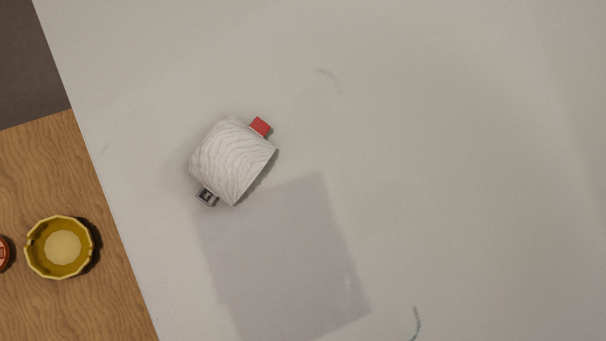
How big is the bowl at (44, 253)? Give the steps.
Physical span ≈ 7.2 cm
Edge pixels: (26, 258), (91, 236)
Span in pixels = √((91 - 26)² + (258 - 236)²) = 69 px
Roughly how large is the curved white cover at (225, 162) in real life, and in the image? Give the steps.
Physical span ≈ 10.9 cm
Edge pixels: (198, 198), (260, 119)
Span in pixels = √((260 - 198)² + (198 - 119)²) = 100 px
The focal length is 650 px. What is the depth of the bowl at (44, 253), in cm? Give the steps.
Depth = focal length × physical span / span in pixels = 650 × 7.2 / 69 = 67.8 cm
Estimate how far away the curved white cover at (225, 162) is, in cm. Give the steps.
Depth = focal length × physical span / span in pixels = 650 × 10.9 / 100 = 70.8 cm
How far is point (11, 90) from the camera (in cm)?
139.6
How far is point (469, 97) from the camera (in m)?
0.80
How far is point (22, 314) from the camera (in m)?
0.74
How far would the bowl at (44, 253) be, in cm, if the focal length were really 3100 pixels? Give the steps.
Depth = focal length × physical span / span in pixels = 3100 × 7.2 / 69 = 323.5 cm
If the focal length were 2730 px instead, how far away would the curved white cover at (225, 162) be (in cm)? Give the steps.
Depth = focal length × physical span / span in pixels = 2730 × 10.9 / 100 = 297.6 cm
